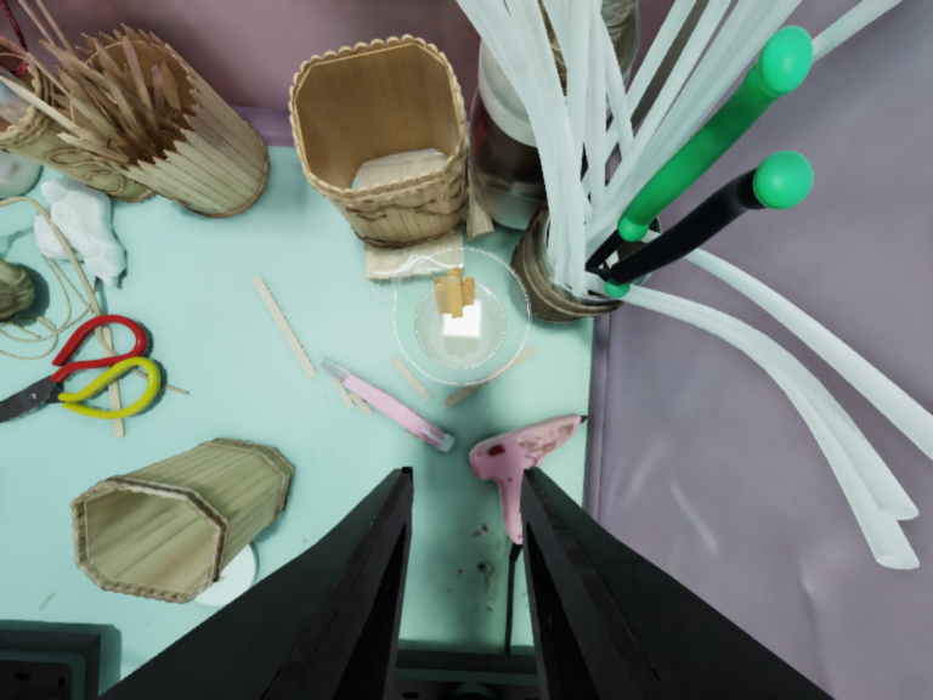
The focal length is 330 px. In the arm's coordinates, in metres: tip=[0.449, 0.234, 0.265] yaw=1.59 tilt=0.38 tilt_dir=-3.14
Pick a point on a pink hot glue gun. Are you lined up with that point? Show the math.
Pink hot glue gun: at (496, 457)
Going straight down, the gripper lands at: (464, 383)
Gap right in the picture ≈ 0.032 m
Gap up in the picture ≈ -0.068 m
Picture right, in the arm's axes = (cos(yaw), sin(yaw)) = (cos(1.59), sin(1.59)) = (-0.019, 1.000)
Picture up, in the arm's axes = (-sin(yaw), cos(yaw)) = (-1.000, -0.019)
Move = gap right · picture right + gap up · picture up = 0.032 · (-0.019, 1.000) + (-0.068) · (-1.000, -0.019) = (0.067, 0.033) m
Goal = tip + move = (0.449, 0.234) + (0.067, 0.033) = (0.516, 0.267) m
Length of the move = √(0.067² + 0.033²) = 0.075 m
Lined up (within 0.02 m)? 0.075 ≥ 0.02, so no
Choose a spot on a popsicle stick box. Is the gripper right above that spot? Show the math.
Popsicle stick box: at (184, 519)
Going straight down, the gripper lands at: (464, 383)
Gap right in the picture ≈ -0.268 m
Gap up in the picture ≈ -0.130 m
Picture right, in the arm's axes = (cos(yaw), sin(yaw)) = (cos(1.59), sin(1.59)) = (-0.019, 1.000)
Picture up, in the arm's axes = (-sin(yaw), cos(yaw)) = (-1.000, -0.019)
Move = gap right · picture right + gap up · picture up = -0.268 · (-0.019, 1.000) + (-0.130) · (-1.000, -0.019) = (0.135, -0.266) m
Goal = tip + move = (0.449, 0.234) + (0.135, -0.266) = (0.584, -0.032) m
Length of the move = √(0.135² + (-0.266)²) = 0.298 m
Lined up (within 0.02 m)? 0.298 ≥ 0.02, so no
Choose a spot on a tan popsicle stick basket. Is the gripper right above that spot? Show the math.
Tan popsicle stick basket: at (371, 89)
Going straight down, the gripper lands at: (464, 383)
Gap right in the picture ≈ -0.068 m
Gap up in the picture ≈ 0.218 m
Picture right, in the arm's axes = (cos(yaw), sin(yaw)) = (cos(1.59), sin(1.59)) = (-0.019, 1.000)
Picture up, in the arm's axes = (-sin(yaw), cos(yaw)) = (-1.000, -0.019)
Move = gap right · picture right + gap up · picture up = -0.068 · (-0.019, 1.000) + 0.218 · (-1.000, -0.019) = (-0.217, -0.072) m
Goal = tip + move = (0.449, 0.234) + (-0.217, -0.072) = (0.232, 0.162) m
Length of the move = √((-0.217)² + (-0.072)²) = 0.229 m
Lined up (within 0.02 m)? 0.229 ≥ 0.02, so no
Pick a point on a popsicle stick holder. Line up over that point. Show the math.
Popsicle stick holder: at (152, 136)
Going straight down, the gripper lands at: (464, 383)
Gap right in the picture ≈ -0.257 m
Gap up in the picture ≈ 0.207 m
Picture right, in the arm's axes = (cos(yaw), sin(yaw)) = (cos(1.59), sin(1.59)) = (-0.019, 1.000)
Picture up, in the arm's axes = (-sin(yaw), cos(yaw)) = (-1.000, -0.019)
Move = gap right · picture right + gap up · picture up = -0.257 · (-0.019, 1.000) + 0.207 · (-1.000, -0.019) = (-0.202, -0.261) m
Goal = tip + move = (0.449, 0.234) + (-0.202, -0.261) = (0.247, -0.027) m
Length of the move = √((-0.202)² + (-0.261)²) = 0.330 m
Lined up already (within 0.02 m)? 0.330 ≥ 0.02, so no
